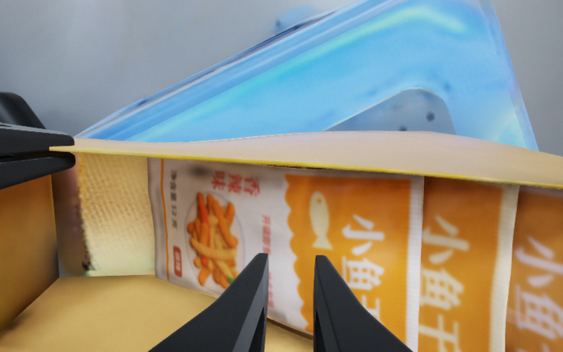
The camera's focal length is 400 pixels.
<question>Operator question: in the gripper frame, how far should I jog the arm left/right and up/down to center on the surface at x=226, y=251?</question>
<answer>left 25 mm and down 20 mm</answer>
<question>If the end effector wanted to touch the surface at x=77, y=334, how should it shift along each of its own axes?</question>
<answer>left 76 mm, down 39 mm and forward 8 mm</answer>
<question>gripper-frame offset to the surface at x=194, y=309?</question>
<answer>left 39 mm, down 45 mm and forward 26 mm</answer>
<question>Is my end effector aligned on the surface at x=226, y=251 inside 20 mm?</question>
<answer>no</answer>
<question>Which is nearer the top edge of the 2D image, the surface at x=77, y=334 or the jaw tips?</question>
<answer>the jaw tips</answer>
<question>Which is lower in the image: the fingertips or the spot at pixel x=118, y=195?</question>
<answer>the fingertips</answer>
